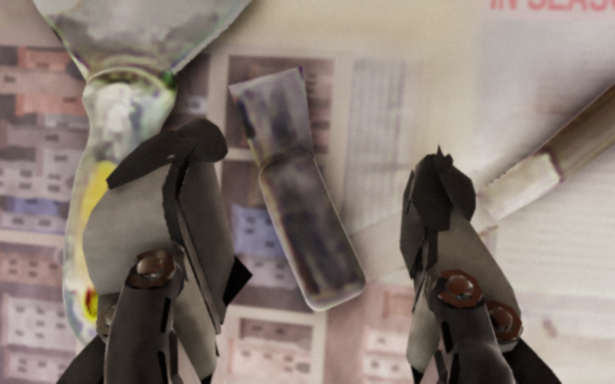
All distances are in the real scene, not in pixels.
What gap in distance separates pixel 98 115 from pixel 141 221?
0.101 metres

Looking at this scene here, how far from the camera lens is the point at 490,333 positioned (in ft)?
0.250

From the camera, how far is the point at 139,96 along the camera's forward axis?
0.166m

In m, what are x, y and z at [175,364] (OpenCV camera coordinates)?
(-0.022, 0.029, 0.072)

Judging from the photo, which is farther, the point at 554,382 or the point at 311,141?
the point at 311,141

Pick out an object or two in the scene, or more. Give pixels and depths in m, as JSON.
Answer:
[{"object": "wooden handled chisel", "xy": [503, 193], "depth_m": 0.163}, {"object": "small dark scraper", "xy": [294, 223], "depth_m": 0.165}]

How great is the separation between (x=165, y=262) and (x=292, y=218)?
0.086 meters

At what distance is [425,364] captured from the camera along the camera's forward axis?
0.099 metres

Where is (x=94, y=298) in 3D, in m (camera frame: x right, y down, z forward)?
(-0.085, 0.042, 0.168)

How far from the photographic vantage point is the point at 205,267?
4.24 inches

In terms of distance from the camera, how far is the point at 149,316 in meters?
0.072

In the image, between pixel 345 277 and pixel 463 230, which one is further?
pixel 345 277

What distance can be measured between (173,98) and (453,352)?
0.146 metres

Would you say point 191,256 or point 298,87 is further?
point 298,87

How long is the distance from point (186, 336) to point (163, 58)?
0.403 ft

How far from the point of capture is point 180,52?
0.172 meters

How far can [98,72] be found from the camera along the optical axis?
0.174 metres

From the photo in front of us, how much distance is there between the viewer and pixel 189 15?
6.80 inches
